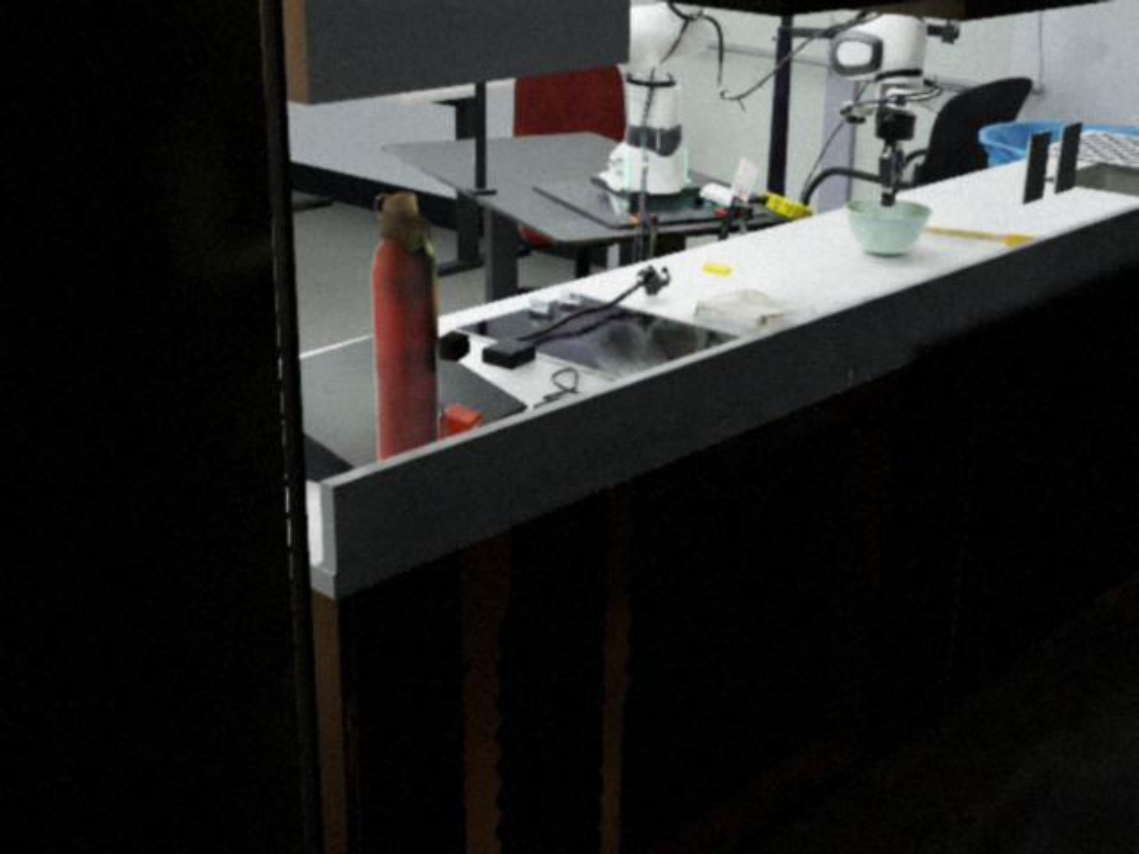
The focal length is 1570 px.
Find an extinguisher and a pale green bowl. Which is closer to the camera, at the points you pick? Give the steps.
Extinguisher: at (411, 402), depth ≈ 179.0 cm
Pale green bowl: at (892, 223), depth ≈ 292.8 cm
Comparison: 179.0 < 292.8
Closer to the camera: extinguisher
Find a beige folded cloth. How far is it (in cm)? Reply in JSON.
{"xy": [725, 310], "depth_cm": 256.1}
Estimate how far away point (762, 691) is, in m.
2.573
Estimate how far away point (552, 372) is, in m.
2.323
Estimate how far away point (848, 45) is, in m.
2.920
